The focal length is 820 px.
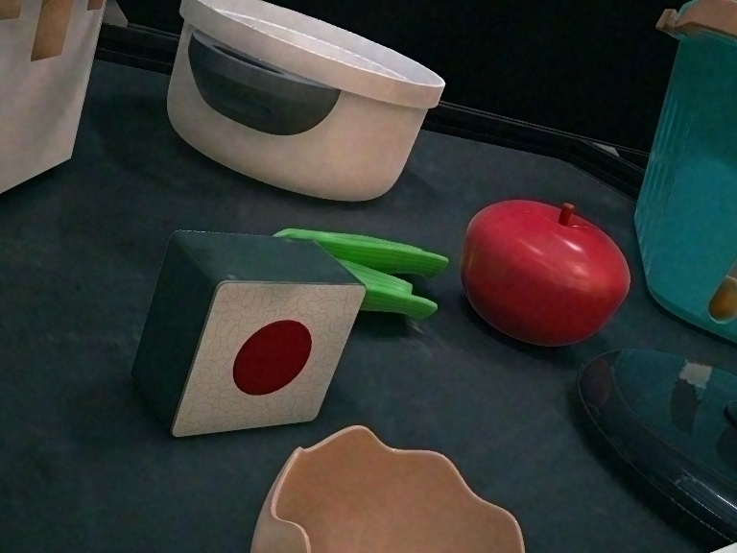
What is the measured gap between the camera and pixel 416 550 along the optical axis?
135mm

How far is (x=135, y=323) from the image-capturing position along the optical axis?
0.648ft

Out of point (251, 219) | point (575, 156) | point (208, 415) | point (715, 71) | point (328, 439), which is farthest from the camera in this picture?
point (575, 156)

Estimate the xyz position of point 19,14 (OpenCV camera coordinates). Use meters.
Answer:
(-0.083, -0.062, 0.196)

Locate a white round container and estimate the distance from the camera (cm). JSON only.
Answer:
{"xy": [300, 124], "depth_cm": 30.7}

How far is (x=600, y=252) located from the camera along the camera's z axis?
256mm

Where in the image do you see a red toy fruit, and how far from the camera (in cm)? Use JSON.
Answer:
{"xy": [565, 291], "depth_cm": 25.0}

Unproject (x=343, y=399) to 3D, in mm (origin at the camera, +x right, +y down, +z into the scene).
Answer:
(-6, 30, 199)

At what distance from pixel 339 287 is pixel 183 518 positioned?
54 millimetres

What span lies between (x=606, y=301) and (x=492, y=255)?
3.8 cm

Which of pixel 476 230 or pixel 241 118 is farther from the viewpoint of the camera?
pixel 241 118

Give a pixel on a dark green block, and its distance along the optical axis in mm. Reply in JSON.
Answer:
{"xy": [246, 300], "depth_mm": 155}

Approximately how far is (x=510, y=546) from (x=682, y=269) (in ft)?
0.838

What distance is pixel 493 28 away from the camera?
58.8 cm

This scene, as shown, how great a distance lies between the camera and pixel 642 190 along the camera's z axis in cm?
49.9

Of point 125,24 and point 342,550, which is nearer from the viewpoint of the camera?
point 342,550

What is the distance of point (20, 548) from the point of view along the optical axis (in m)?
0.125

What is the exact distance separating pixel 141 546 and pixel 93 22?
0.166 metres

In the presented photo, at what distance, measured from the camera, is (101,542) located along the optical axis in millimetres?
132

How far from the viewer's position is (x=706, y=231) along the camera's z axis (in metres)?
0.339
